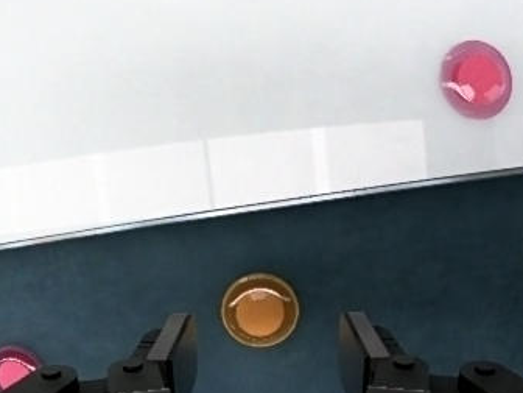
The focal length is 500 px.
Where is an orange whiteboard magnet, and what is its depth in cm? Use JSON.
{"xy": [274, 304], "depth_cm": 19.0}
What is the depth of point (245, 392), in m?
0.205
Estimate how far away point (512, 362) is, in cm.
20.3
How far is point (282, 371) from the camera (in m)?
0.203
